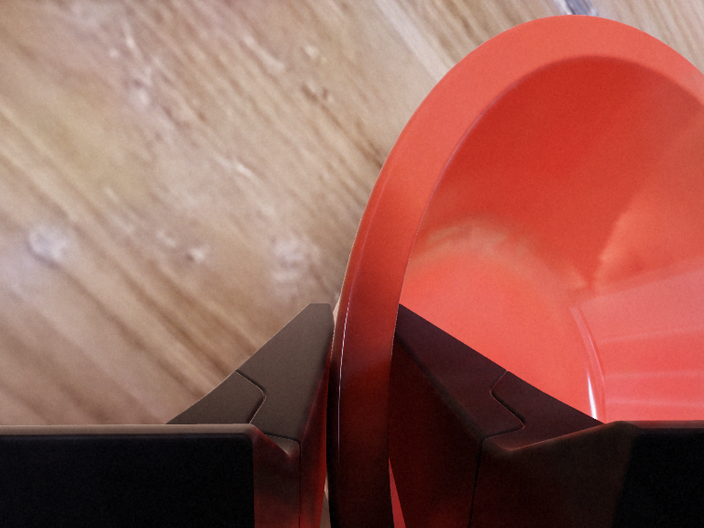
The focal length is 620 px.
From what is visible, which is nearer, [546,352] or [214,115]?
[214,115]

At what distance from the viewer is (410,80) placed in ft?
0.607

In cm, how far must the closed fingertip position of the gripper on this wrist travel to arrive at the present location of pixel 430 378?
3.8

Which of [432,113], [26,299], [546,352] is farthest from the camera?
[546,352]

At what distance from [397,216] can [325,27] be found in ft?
0.333

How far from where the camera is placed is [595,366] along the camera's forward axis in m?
0.193

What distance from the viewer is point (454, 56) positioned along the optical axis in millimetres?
197

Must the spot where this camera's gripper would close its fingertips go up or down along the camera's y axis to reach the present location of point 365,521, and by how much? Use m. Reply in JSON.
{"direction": "down", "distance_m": 0.020}

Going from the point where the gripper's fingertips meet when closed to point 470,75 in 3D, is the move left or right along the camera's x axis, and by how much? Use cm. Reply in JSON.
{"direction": "right", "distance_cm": 2.0}

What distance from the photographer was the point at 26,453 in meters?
0.035

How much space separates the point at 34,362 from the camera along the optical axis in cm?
12.0

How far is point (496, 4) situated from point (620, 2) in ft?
0.254

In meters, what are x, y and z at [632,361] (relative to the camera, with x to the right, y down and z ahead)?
(0.085, 0.030, 0.188)

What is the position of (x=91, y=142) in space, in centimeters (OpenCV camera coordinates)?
(-5.5, -2.6, 13.2)

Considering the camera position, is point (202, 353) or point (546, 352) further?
point (546, 352)

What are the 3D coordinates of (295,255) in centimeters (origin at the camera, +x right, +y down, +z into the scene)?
(-1.4, -0.2, 15.5)

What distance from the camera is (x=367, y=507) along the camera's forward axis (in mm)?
79

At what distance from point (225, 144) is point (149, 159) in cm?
1.9

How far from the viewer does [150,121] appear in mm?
140

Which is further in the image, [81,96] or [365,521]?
[81,96]

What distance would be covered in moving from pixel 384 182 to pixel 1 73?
0.087 metres

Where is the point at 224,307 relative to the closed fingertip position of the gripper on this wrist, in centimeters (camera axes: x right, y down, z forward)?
(-2.9, -0.2, 3.1)

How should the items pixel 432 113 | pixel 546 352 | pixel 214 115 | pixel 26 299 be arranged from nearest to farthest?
pixel 432 113, pixel 26 299, pixel 214 115, pixel 546 352

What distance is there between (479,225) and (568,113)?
43mm

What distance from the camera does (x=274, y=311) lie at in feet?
0.491

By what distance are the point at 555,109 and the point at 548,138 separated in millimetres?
12

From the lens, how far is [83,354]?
125 millimetres
